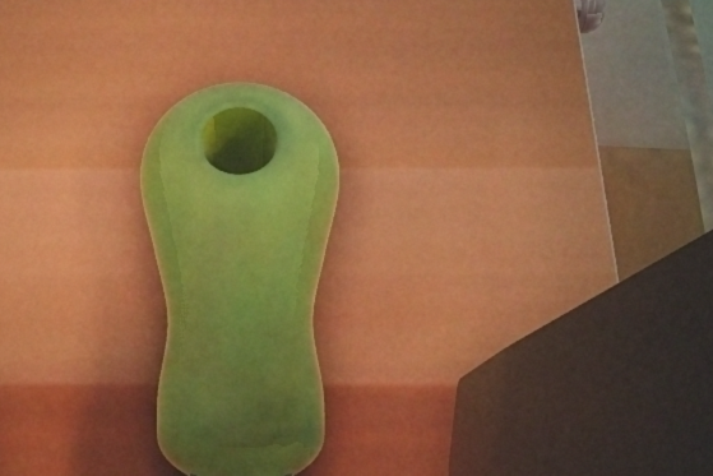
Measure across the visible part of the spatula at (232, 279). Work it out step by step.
Actual size: about 1.8 cm
Edge pixels: (161, 279), (318, 279)
Size in pixels = 318 - 161 = 157 px
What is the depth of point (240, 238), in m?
0.11
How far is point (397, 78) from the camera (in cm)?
14.3
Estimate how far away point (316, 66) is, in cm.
14.4
